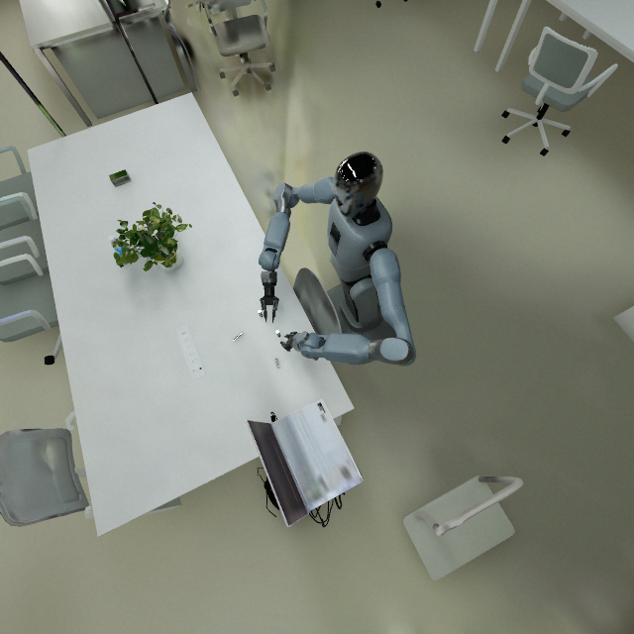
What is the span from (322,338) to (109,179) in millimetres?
1856

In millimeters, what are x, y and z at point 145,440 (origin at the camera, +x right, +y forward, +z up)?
(-777, 1611, -557)

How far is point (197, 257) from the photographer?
2.000m

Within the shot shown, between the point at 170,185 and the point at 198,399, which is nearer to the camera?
the point at 198,399

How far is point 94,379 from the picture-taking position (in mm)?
1735

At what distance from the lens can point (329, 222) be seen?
1462 millimetres

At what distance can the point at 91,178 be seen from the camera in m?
2.274

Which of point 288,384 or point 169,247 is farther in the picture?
point 169,247

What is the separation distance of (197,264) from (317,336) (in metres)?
0.960

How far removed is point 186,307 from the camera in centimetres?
187.4

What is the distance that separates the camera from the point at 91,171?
2.299 metres

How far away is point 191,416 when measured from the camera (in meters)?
1.645

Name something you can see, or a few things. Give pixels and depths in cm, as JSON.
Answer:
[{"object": "green plant", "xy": [165, 230], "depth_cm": 176.8}, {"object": "laptop", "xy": [305, 474], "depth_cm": 138.4}]

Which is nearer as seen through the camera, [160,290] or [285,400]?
[285,400]

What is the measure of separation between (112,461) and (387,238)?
5.005 ft

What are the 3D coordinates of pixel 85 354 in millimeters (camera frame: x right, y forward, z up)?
(-1163, 1791, -187)

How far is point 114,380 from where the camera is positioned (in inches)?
68.07

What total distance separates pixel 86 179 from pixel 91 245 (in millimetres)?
531
